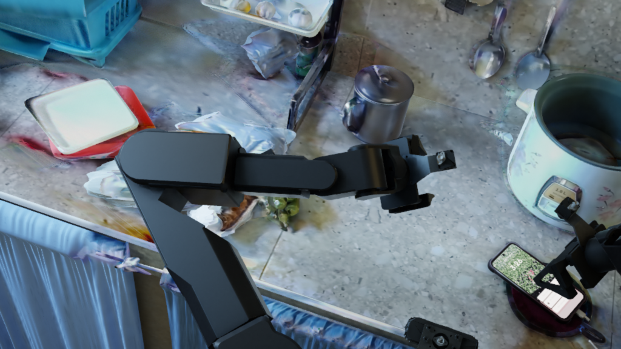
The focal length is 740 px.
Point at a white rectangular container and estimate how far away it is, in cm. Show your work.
Position in the image: (92, 110)
Edge pixels: (42, 129), (121, 98)
Size in pixels = √((121 − 42)² + (129 − 98)²) = 85 px
True size ≈ 16.3 cm
Distance = focal length × true size ÷ size in pixels = 740 × 16.3 ÷ 85 = 141.9 cm
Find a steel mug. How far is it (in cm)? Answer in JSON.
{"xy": [374, 130], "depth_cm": 150.3}
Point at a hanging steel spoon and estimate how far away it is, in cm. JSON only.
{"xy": [533, 64], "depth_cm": 150.2}
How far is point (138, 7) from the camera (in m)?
1.692
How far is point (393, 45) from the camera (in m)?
1.584
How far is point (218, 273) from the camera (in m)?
1.010
